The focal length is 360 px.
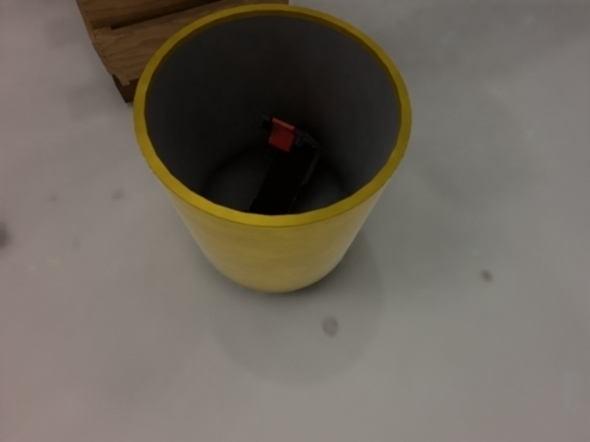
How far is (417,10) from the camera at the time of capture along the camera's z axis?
23.3cm

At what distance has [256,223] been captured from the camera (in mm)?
84

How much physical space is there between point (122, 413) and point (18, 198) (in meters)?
0.111

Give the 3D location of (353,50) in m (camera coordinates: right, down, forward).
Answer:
(0.019, -0.055, 0.114)

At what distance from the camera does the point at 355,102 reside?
12.9 cm

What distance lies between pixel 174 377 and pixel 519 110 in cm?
22.6

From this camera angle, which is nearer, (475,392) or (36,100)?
(475,392)

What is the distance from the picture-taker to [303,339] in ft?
0.496

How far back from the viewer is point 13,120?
18.5 cm

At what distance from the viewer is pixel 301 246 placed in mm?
100

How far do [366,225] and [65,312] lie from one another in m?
0.138

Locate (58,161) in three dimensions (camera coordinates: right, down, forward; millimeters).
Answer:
(-118, -30, 177)

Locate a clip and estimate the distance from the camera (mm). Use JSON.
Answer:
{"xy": [289, 166], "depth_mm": 156}

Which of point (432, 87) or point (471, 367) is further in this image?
point (432, 87)

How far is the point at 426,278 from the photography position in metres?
0.164

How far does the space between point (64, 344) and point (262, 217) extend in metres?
0.118

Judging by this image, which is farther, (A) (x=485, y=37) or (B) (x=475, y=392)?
(A) (x=485, y=37)

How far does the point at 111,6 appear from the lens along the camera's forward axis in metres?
0.155
